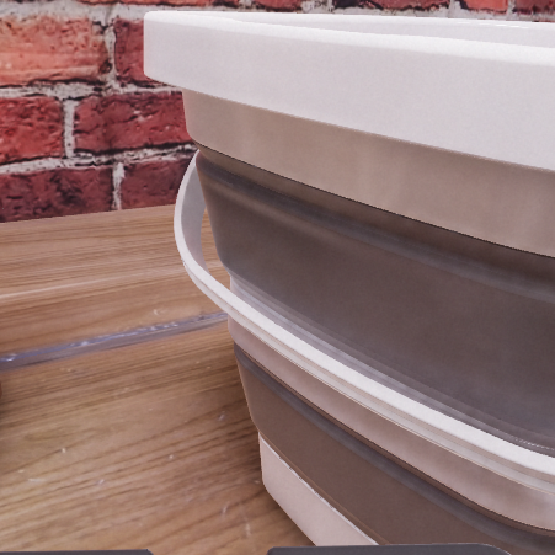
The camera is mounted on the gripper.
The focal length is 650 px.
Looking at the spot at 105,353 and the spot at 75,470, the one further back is the spot at 105,353.
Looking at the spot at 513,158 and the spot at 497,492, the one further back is the spot at 497,492.
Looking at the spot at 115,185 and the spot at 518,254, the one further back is the spot at 115,185.
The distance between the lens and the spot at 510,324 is 145 millimetres.
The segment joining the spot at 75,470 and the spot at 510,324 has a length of 230 millimetres.
